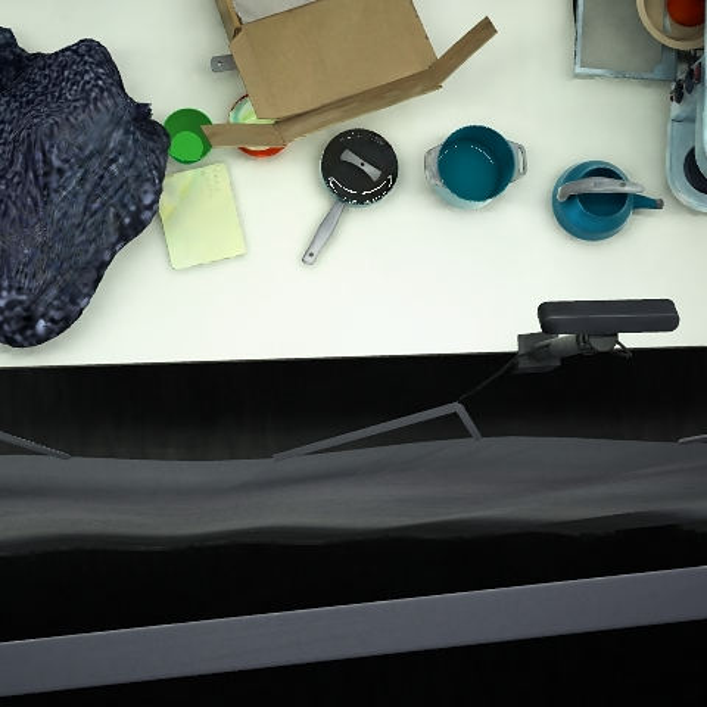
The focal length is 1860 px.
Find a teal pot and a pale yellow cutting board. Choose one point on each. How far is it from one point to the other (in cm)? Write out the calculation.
Teal pot: pixel (476, 174), depth ≈ 275.3 cm
Pale yellow cutting board: pixel (190, 233), depth ≈ 271.2 cm
Offset across the image ≈ 43.2 cm
Depth offset = 275.3 - 271.2 = 4.1 cm
Straight-line distance = √(offset across the image² + depth offset²) = √(43.2² + 4.1²) = 43.4 cm
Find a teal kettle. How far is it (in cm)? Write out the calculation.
Pixel: (606, 209)
Edge pixels: (582, 162), (621, 231)
Apparent size = √((621 - 582)² + (231 - 162)²) = 79 px
Actual size ≈ 11.7 cm
Distance from the camera = focal length × actual size / apparent size = 1860 × 11.7 / 79 = 275.5 cm
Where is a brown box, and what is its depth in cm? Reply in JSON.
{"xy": [277, 55], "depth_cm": 263.1}
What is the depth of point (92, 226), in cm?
256.9
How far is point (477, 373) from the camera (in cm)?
350.0
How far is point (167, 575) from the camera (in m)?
3.422
